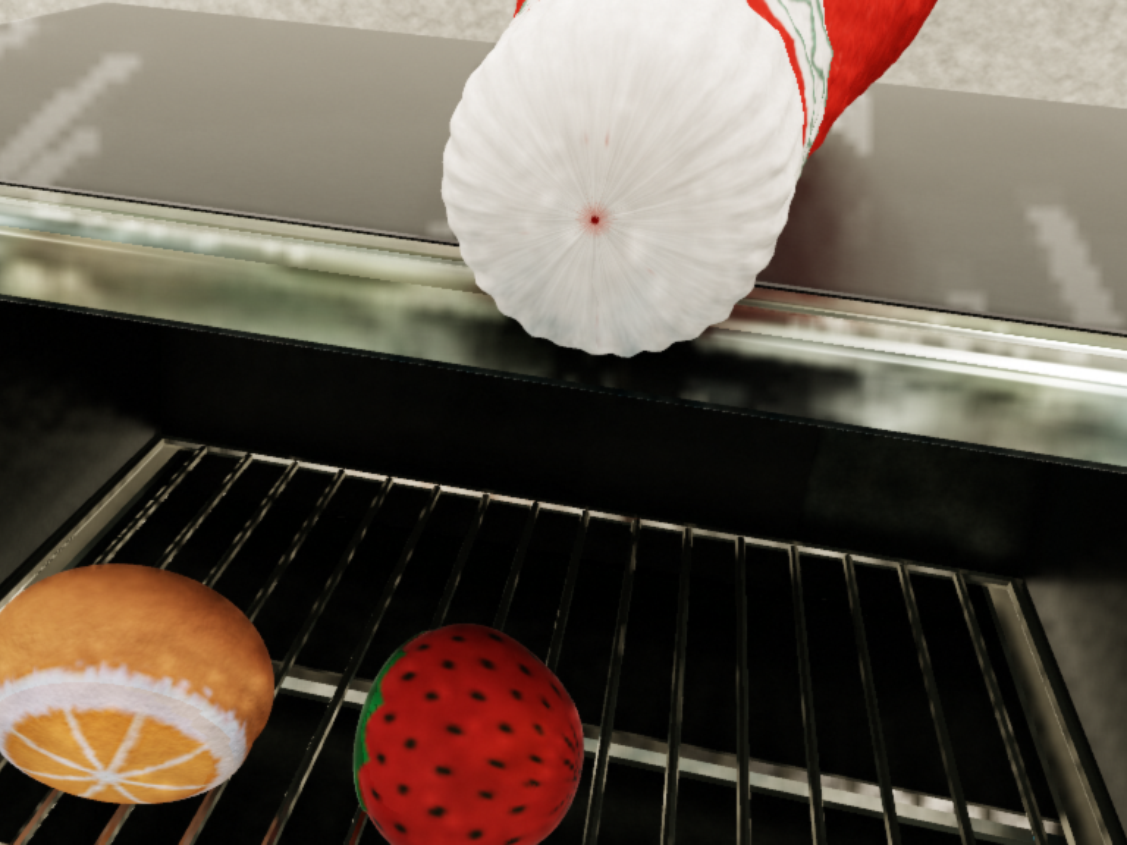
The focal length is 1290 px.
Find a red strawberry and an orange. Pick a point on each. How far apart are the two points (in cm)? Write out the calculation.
Red strawberry: at (430, 726), depth ≈ 23.4 cm
Orange: at (163, 671), depth ≈ 23.0 cm
Gap in the image plane ≈ 4.9 cm
Depth gap = 23.4 - 23.0 = 0.4 cm
Straight-line distance = sqrt(gap in the image plane^2 + depth gap^2) = sqrt(4.9^2 + 0.4^2) = 4.9 cm
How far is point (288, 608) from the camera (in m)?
0.38
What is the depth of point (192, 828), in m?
0.26
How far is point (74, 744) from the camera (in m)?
0.23
